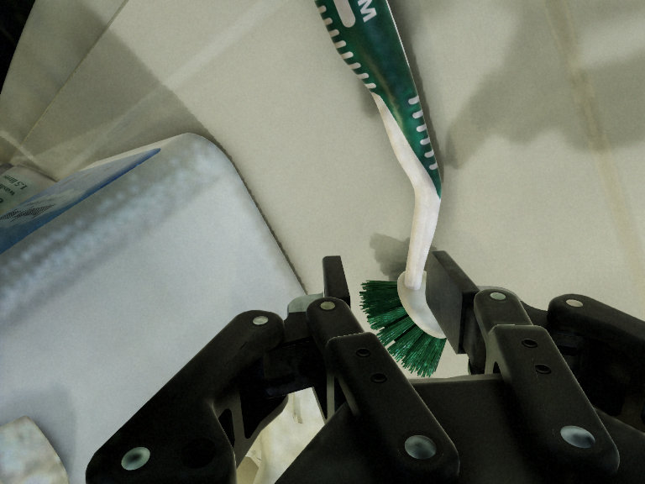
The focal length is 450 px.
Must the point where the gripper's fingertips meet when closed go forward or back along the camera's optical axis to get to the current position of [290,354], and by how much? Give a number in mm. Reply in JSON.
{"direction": "back", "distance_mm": 54}

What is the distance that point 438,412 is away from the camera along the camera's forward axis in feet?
0.287

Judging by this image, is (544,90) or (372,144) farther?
(372,144)

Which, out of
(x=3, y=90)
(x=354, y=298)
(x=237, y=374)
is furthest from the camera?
(x=3, y=90)

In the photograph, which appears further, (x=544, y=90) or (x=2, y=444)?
(x=2, y=444)

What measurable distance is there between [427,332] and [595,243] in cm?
8.2

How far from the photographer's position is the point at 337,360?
0.094m

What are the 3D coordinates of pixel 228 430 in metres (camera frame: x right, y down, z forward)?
(-0.021, 0.043, 0.102)

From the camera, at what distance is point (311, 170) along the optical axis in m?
0.248

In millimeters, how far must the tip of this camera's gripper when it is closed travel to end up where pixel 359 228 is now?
87

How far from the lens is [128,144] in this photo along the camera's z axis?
1.142 ft

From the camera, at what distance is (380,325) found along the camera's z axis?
22.8cm

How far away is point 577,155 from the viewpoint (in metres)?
0.162

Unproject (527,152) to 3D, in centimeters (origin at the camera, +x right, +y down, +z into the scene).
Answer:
(7.8, -3.4, 17.2)

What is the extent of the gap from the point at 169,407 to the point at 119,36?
10.05 inches

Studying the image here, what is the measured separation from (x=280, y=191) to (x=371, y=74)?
0.122 metres

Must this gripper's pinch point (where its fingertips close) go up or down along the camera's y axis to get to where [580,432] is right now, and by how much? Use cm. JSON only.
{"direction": "down", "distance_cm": 1.7}

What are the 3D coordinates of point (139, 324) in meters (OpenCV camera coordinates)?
(-0.098, 0.044, 0.241)

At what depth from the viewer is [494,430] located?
82 millimetres

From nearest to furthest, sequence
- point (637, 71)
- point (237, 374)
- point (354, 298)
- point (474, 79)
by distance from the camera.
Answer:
point (237, 374) → point (637, 71) → point (474, 79) → point (354, 298)

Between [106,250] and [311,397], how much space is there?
23.9cm

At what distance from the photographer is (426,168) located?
187 mm

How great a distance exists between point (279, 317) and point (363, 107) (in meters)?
0.120

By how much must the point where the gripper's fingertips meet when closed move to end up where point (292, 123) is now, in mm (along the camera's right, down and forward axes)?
(-39, -75, 62)

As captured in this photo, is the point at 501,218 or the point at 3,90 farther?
the point at 3,90

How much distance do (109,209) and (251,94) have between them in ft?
0.316

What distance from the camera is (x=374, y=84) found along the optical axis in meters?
0.169
